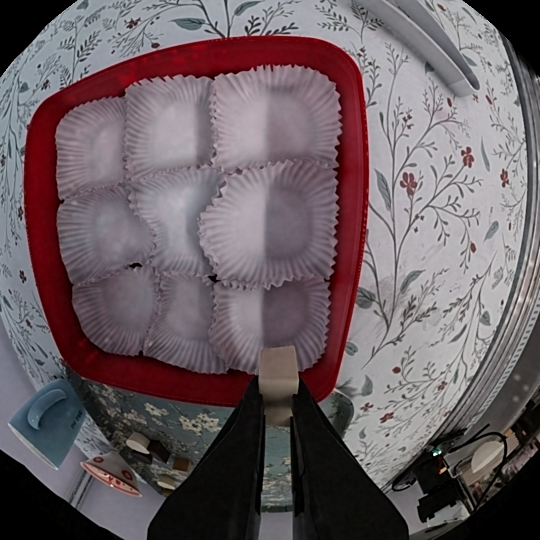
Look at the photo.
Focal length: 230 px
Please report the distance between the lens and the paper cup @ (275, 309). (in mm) 156
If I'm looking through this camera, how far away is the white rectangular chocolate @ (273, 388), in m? 0.075
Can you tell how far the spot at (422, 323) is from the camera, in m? 0.164
